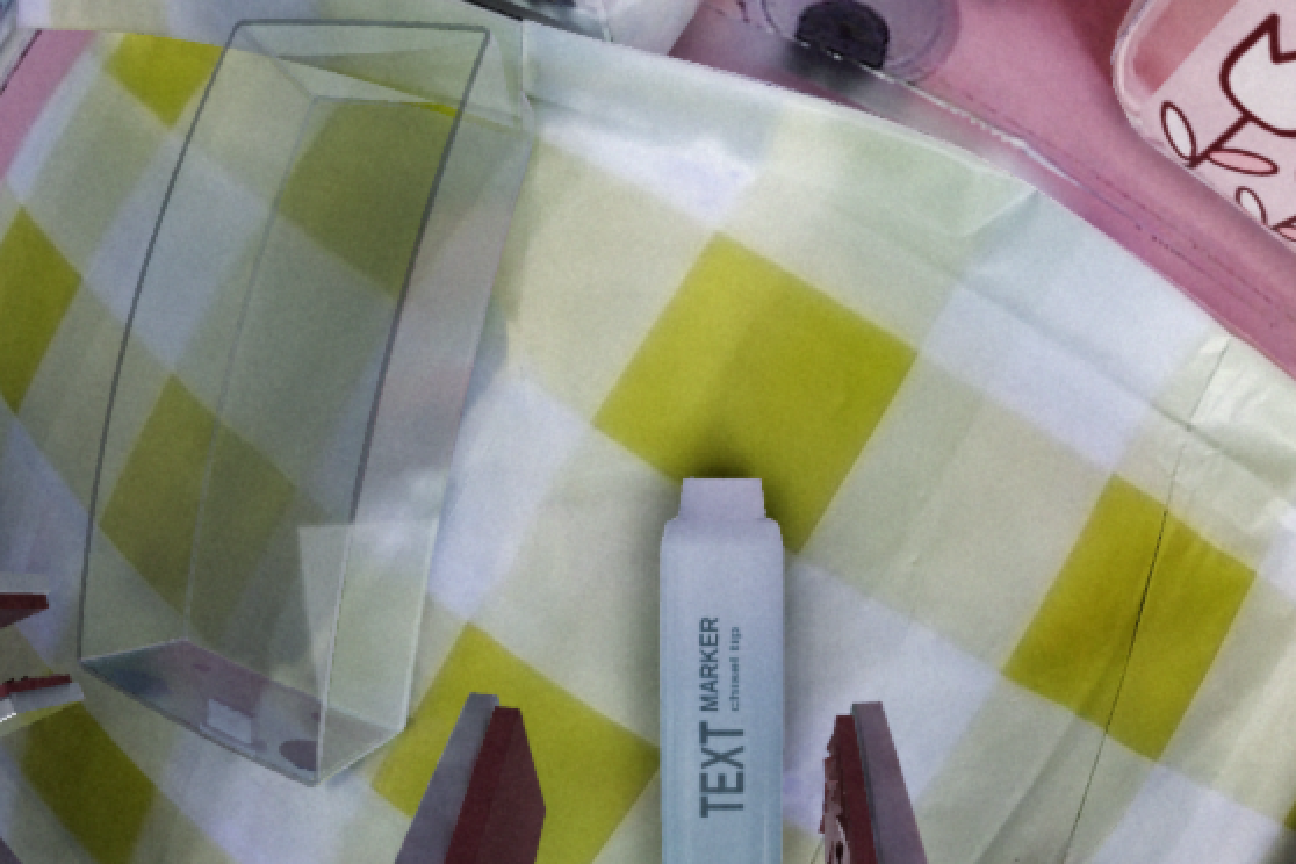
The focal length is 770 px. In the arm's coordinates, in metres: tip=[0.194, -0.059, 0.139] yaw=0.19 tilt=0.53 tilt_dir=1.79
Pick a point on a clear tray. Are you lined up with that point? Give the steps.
Clear tray: at (349, 252)
Spot straight below the gripper: (702, 663)
Offset right in the image ≈ -0.089 m
Offset up in the image ≈ 0.092 m
Image right, in the arm's axes = (cos(yaw), sin(yaw)) = (cos(0.19), sin(0.19)) = (0.982, 0.189)
Image up, in the arm's axes = (-sin(yaw), cos(yaw)) = (-0.189, 0.982)
Move = offset right × image right + offset up × image up = -0.089 × (0.982, 0.189) + 0.092 × (-0.189, 0.982) = (-0.105, 0.074) m
Goal = tip + move = (0.194, -0.059) + (-0.105, 0.074) = (0.089, 0.015) m
Distance to move = √((-0.105)² + 0.074²) = 0.128 m
Lined up (within 0.02 m)? 0.128 ≥ 0.02, so no
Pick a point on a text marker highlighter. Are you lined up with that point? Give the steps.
Text marker highlighter: at (707, 769)
Spot straight below the gripper: (702, 663)
Offset right in the image ≈ 0.001 m
Offset up in the image ≈ -0.024 m
Image right, in the arm's axes = (cos(yaw), sin(yaw)) = (cos(0.19), sin(0.19)) = (0.982, 0.189)
Image up, in the arm's axes = (-sin(yaw), cos(yaw)) = (-0.189, 0.982)
Move = offset right × image right + offset up × image up = 0.001 × (0.982, 0.189) + (-0.024) × (-0.189, 0.982) = (0.006, -0.023) m
Goal = tip + move = (0.194, -0.059) + (0.006, -0.023) = (0.200, -0.082) m
Distance to move = √(0.006² + (-0.023)²) = 0.024 m
Lined up (within 0.02 m)? 0.024 ≥ 0.02, so no
